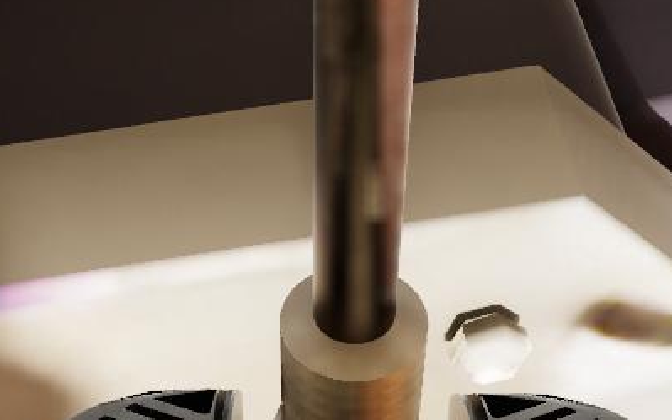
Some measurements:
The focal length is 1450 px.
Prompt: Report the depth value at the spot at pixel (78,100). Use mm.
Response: About 190 millimetres from the camera.

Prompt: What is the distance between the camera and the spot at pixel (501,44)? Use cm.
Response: It's 19.1 centimetres away.

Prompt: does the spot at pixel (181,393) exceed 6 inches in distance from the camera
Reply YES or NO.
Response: NO

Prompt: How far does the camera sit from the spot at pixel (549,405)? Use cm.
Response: Around 10.3 centimetres.

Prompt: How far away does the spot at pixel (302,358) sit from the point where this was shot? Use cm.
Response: It's 9.2 centimetres away.

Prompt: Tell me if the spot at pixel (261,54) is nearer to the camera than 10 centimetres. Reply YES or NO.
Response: NO

